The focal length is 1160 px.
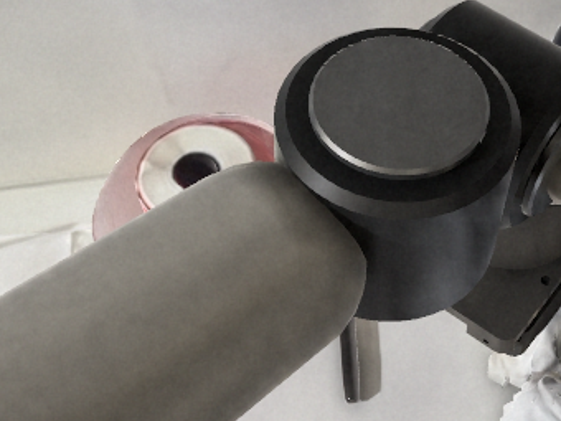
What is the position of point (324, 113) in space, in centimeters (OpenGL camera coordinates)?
(1.1, 2.4, -29.1)

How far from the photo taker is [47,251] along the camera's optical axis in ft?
2.606

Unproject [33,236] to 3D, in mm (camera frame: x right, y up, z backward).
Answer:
(-166, -18, -802)

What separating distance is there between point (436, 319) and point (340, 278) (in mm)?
460

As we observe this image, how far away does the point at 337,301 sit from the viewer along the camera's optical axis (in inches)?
11.26

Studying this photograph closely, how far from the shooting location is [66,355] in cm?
25.7

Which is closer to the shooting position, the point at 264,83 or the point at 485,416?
the point at 485,416

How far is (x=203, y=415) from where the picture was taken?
0.271 metres

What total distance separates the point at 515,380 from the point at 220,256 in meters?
0.461

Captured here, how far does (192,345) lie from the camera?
26.6cm

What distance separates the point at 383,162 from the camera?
0.282 meters

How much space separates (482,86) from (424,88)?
15 mm

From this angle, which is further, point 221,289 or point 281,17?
point 281,17

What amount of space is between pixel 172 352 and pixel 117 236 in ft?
0.114

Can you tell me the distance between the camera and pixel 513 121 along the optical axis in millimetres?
295

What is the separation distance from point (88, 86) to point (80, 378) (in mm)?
500

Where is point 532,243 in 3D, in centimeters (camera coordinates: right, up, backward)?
(9.3, -1.2, -42.6)

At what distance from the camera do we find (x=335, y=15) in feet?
2.283

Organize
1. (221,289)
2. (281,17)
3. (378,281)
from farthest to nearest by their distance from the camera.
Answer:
(281,17)
(378,281)
(221,289)

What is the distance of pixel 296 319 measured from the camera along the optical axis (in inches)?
10.99

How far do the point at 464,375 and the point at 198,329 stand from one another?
469mm

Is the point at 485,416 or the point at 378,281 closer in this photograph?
the point at 378,281

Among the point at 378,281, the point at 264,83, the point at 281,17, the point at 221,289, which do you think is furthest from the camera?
the point at 264,83
